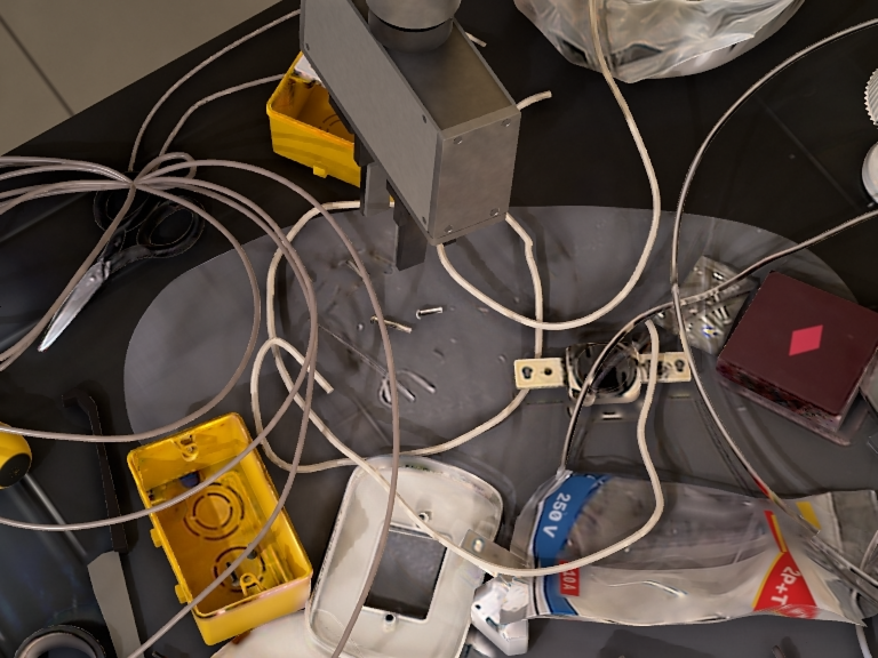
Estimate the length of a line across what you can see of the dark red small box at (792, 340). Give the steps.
Physical size ≈ 7.4 cm
Edges: (743, 316), (864, 376)
Apparent size = √((864 - 743)² + (376 - 316)²) = 135 px
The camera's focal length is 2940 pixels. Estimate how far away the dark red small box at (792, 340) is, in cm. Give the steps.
Depth = focal length · physical size / apparent size = 2940 · 7.4 / 135 = 161.2 cm
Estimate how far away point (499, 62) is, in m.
1.723
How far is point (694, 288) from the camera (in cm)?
164.1
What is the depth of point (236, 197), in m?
1.604
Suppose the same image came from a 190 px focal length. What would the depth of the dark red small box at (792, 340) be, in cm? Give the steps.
Depth = focal length · physical size / apparent size = 190 · 7.4 / 135 = 10.4 cm
